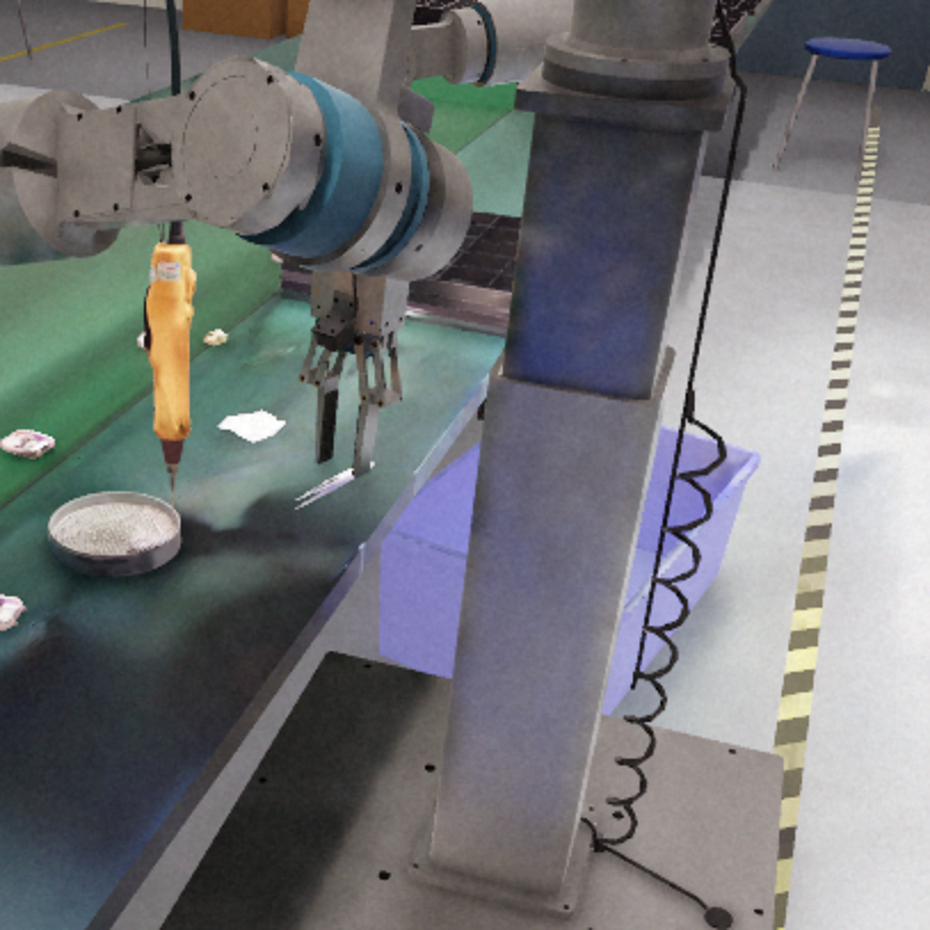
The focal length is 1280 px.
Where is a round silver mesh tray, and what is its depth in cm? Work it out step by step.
Location: (87, 528)
Edge pixels: (48, 533), (180, 533)
Size in pixels = 180 − 48 = 132 px
Physical size ≈ 12.1 cm
Distance from the camera = focal length × physical size ÷ size in pixels = 1280 × 12.1 ÷ 132 = 117.3 cm
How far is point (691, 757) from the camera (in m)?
1.53
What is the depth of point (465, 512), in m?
2.38
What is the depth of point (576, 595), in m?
1.12
